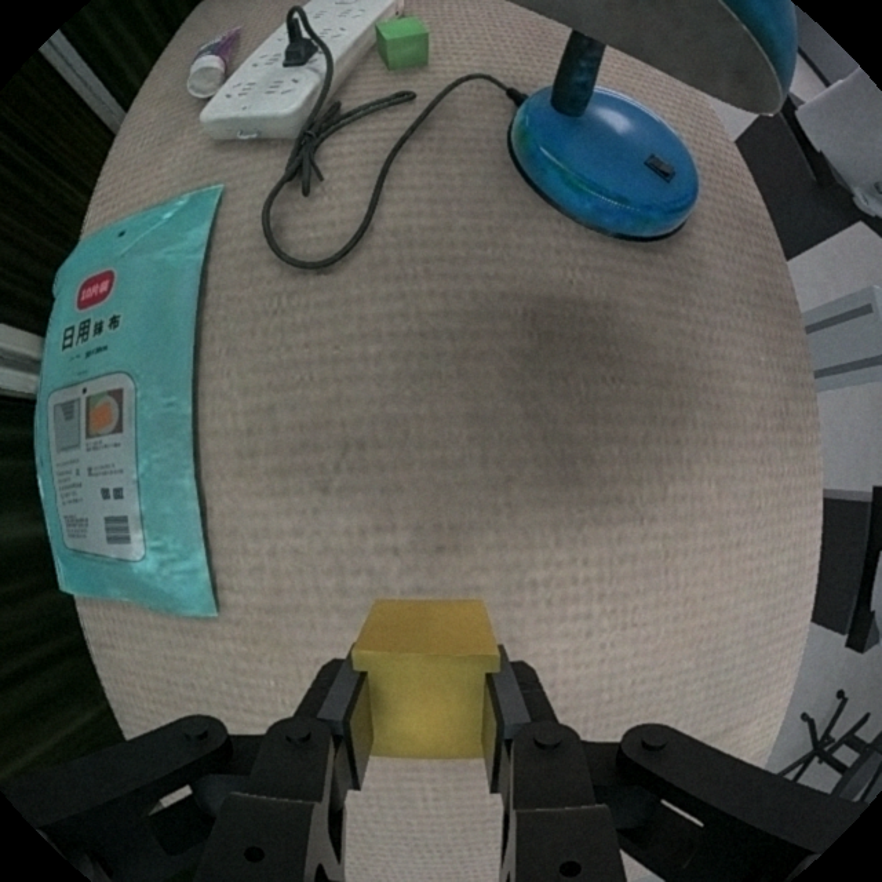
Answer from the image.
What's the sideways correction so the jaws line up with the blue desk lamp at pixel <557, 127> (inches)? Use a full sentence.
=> The side offset from the fingertips to the blue desk lamp at pixel <557, 127> works out to 3.0 in to the right.
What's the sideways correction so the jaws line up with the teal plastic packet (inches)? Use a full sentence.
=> The side offset from the fingertips to the teal plastic packet works out to 7.0 in to the left.
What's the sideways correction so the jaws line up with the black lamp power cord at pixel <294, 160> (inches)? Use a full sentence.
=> The side offset from the fingertips to the black lamp power cord works out to 3.6 in to the left.
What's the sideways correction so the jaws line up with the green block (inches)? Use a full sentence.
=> The side offset from the fingertips to the green block works out to 0.9 in to the left.
